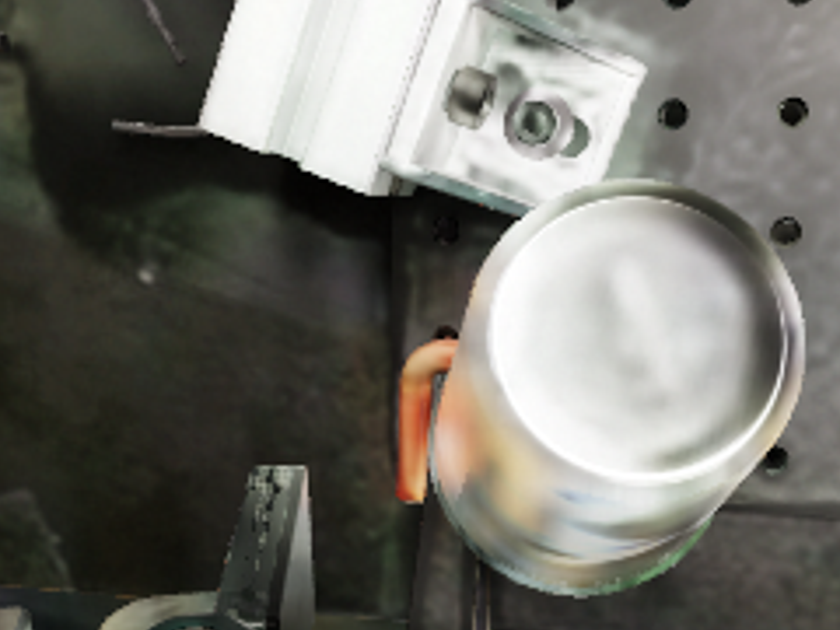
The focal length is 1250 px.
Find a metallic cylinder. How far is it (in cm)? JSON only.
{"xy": [617, 393], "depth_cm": 18.6}
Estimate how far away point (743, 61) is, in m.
0.269
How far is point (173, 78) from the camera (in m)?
0.309
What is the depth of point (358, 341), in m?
0.312
